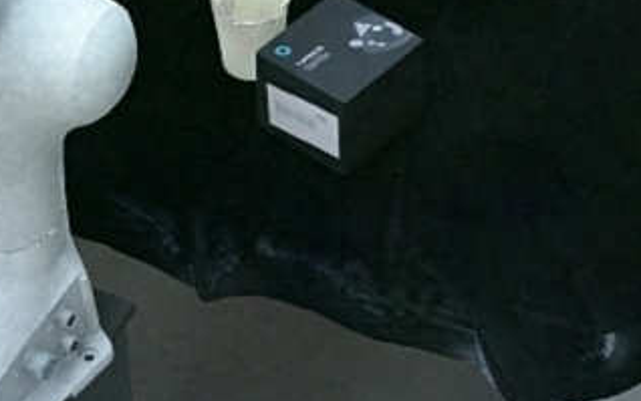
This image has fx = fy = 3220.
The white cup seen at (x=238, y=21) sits 9.5 ft from the camera.
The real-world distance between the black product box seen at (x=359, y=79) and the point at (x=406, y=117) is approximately 0.3 ft.
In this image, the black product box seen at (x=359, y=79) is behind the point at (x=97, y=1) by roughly 1.2 ft.
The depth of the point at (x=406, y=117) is 9.2 ft.
